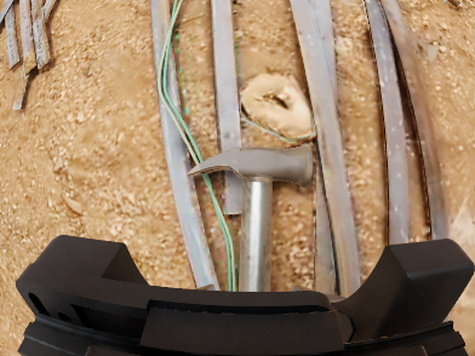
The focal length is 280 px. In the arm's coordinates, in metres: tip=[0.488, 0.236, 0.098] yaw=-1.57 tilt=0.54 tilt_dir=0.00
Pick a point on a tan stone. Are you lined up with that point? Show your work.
Tan stone: at (282, 107)
Spot straight below the gripper: (254, 278)
Error right in the image ≈ 0.021 m
Error up in the image ≈ 0.124 m
Image right, in the arm's axes = (cos(yaw), sin(yaw)) = (cos(-1.57), sin(-1.57)) = (0.001, -1.000)
Image up, in the arm's axes = (-sin(yaw), cos(yaw)) = (1.000, 0.001)
Move = error right × image right + error up × image up = 0.021 × (0.001, -1.000) + 0.124 × (1.000, 0.001) = (0.124, -0.021) m
Goal = tip + move = (0.488, 0.236) + (0.124, -0.021) = (0.612, 0.215) m
Distance to move = √(0.124² + (-0.021)²) = 0.126 m
Lined up (within 0.02 m)? 0.126 ≥ 0.02, so no
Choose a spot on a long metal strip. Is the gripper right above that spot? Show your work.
Long metal strip: at (396, 217)
Spot straight below the gripper: (254, 278)
Error right in the image ≈ 0.113 m
Error up in the image ≈ 0.039 m
Image right, in the arm's axes = (cos(yaw), sin(yaw)) = (cos(-1.57), sin(-1.57)) = (0.001, -1.000)
Image up, in the arm's axes = (-sin(yaw), cos(yaw)) = (1.000, 0.001)
Move = error right × image right + error up × image up = 0.113 × (0.001, -1.000) + 0.039 × (1.000, 0.001) = (0.039, -0.113) m
Goal = tip + move = (0.488, 0.236) + (0.039, -0.113) = (0.527, 0.123) m
Distance to move = √(0.039² + (-0.113)²) = 0.120 m
Lined up (within 0.02 m)? 0.120 ≥ 0.02, so no
